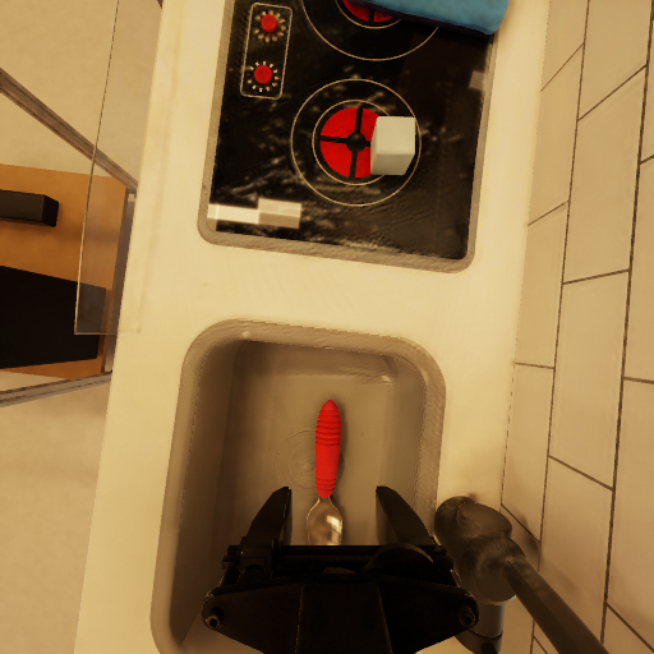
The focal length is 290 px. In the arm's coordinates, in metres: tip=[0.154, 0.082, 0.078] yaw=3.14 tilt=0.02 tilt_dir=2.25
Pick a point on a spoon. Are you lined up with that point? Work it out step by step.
Spoon: at (328, 443)
Going straight down, the gripper lands at: (331, 452)
Error right in the image ≈ -0.002 m
Error up in the image ≈ 0.007 m
Image right, in the arm's axes = (cos(yaw), sin(yaw)) = (cos(3.14), sin(3.14)) = (-1.000, 0.002)
Image up, in the arm's axes = (-sin(yaw), cos(yaw)) = (-0.002, -1.000)
Move = error right × image right + error up × image up = -0.002 × (-1.000, 0.002) + 0.007 × (-0.002, -1.000) = (0.002, -0.007) m
Goal = tip + move = (0.154, 0.082) + (0.002, -0.007) = (0.156, 0.075) m
Distance to move = √(0.002² + (-0.007)²) = 0.007 m
Lined up (within 0.02 m)? 0.007 < 0.02, so yes
